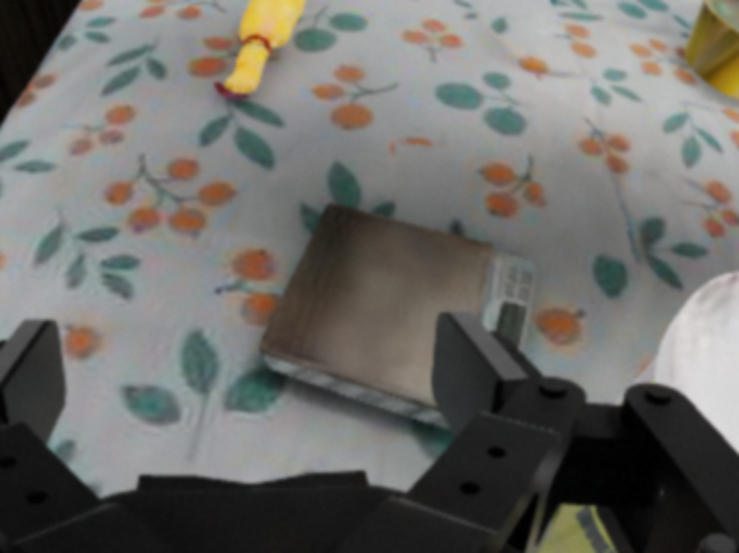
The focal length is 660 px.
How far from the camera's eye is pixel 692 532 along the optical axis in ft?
0.262

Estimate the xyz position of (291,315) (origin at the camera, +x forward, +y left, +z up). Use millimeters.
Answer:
(320, 38, -19)

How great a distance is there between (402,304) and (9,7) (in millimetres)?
752

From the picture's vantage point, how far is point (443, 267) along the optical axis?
1.135 ft

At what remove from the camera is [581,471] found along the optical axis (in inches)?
4.18

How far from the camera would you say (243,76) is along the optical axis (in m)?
0.433

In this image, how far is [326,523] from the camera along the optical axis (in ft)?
0.250

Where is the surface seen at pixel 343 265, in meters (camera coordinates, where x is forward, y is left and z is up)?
(0.341, 0.013, 0.006)

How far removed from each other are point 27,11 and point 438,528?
0.950 m

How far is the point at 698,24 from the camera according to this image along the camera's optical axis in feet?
1.654

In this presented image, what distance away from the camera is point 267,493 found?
0.266ft

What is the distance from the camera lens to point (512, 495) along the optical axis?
0.240 feet

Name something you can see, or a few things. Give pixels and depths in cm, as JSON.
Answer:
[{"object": "yellow rubber chicken", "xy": [280, 14], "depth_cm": 46.2}, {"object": "yellow packing tape roll", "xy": [731, 31], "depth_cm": 46.9}]
